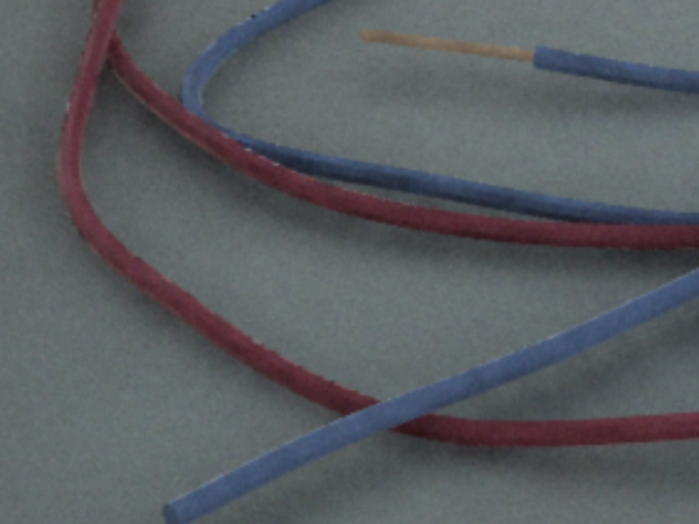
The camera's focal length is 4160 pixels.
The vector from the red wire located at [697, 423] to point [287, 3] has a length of 0.142 metres.
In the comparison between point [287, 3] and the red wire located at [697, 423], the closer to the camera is the red wire located at [697, 423].
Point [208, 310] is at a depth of 0.501 metres.
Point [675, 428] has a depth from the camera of 0.462 metres.
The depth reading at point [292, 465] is 0.461 metres.
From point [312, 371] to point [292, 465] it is 0.028 metres.
